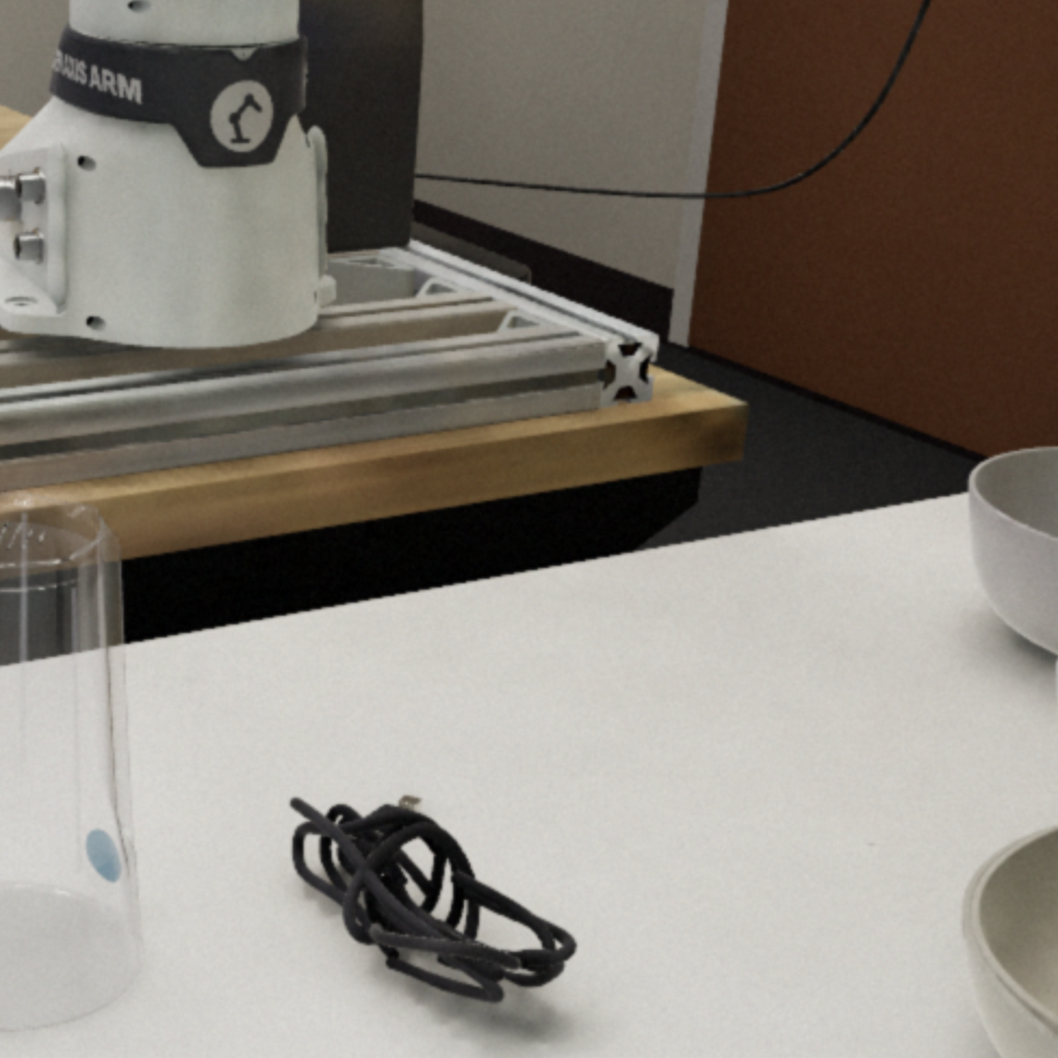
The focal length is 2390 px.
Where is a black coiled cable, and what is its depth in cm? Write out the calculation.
Position in the image: (486, 965)
Endpoints: (371, 945), (461, 846)
Apparent span = √((461 − 371)² + (945 − 846)²) = 134 px
Real span ≈ 4.3 cm
Depth = focal length × real span ÷ apparent span = 2390 × 4.3 ÷ 134 = 76.7 cm
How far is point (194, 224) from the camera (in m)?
1.126
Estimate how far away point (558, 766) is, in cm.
92.8
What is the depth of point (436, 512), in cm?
122.6
